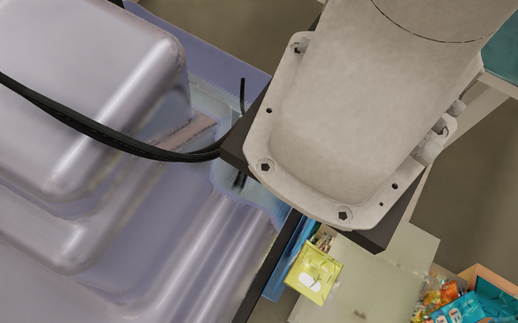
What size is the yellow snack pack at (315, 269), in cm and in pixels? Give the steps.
Real size: about 10.0 cm
Edges: (302, 294), (325, 253)
Apparent size = sqrt((325 - 302)^2 + (294 - 253)^2) = 47 px
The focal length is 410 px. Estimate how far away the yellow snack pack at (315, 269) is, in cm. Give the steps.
Distance = focal length * real size / apparent size = 410 * 10.0 / 47 = 87.2 cm
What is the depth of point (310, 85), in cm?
32.0
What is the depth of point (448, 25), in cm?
25.6
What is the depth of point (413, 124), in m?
0.31
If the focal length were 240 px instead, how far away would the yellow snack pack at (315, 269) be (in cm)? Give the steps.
Distance = focal length * real size / apparent size = 240 * 10.0 / 47 = 51.1 cm
